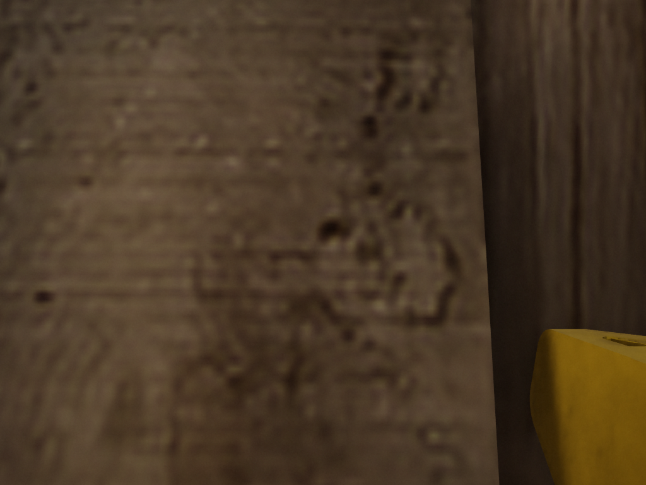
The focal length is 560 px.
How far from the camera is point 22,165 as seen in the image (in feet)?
0.25

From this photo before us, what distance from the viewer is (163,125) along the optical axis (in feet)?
0.26

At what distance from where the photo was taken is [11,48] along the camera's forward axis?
8.0 centimetres

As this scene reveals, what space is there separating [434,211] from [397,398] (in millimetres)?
25

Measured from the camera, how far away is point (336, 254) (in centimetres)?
7.4

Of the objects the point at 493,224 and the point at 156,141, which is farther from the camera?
the point at 493,224

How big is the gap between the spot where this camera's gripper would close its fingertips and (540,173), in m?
0.08

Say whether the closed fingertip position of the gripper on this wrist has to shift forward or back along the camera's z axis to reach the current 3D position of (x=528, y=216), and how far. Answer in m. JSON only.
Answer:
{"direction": "forward", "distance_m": 0.036}

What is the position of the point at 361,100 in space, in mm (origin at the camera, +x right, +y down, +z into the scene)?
(6, -20, 80)

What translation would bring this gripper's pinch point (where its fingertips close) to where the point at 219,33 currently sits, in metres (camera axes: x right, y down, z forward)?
(0.001, -0.049, 0.001)

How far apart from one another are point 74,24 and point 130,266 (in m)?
0.04

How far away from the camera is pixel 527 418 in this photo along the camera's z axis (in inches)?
4.44

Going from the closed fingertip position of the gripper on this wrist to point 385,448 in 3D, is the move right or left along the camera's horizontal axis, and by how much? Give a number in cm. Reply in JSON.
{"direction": "right", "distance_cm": 2.4}

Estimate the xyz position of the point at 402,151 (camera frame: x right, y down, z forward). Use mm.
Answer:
(11, -13, 78)

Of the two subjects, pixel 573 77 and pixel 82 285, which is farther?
pixel 573 77

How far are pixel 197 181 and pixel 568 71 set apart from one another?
0.09 meters

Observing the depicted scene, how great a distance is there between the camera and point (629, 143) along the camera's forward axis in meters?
0.12

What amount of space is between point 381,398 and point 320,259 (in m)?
0.02

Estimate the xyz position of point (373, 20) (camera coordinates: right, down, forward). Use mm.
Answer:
(8, -33, 83)

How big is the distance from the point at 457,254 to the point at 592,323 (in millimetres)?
57

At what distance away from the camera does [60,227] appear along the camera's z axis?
0.07m

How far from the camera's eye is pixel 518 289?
11.5cm

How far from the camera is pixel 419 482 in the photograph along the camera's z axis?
0.07 metres

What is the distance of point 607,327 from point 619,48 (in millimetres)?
60
